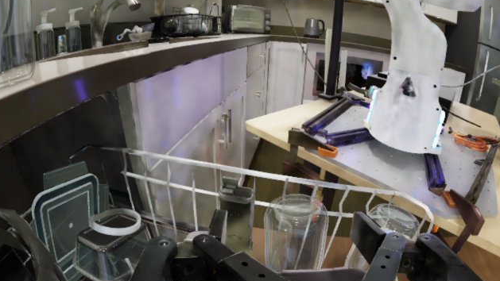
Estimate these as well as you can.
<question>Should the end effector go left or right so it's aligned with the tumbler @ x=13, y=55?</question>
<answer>left</answer>
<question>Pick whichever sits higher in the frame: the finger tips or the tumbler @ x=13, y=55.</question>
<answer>the tumbler @ x=13, y=55</answer>
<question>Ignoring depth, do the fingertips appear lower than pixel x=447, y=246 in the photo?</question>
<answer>nope</answer>
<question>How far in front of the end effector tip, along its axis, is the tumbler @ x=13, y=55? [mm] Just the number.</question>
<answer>5</answer>
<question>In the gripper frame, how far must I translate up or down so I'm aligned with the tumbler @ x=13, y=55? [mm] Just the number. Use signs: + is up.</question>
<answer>+142</answer>
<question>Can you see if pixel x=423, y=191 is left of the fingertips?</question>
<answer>nope</answer>
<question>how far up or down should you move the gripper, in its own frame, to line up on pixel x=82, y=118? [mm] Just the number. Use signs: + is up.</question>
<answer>+67</answer>
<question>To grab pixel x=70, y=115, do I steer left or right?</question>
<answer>left</answer>
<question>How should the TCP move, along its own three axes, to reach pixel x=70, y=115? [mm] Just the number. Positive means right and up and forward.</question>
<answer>-380, +74, +218</answer>
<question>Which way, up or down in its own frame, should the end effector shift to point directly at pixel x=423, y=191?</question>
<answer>down</answer>
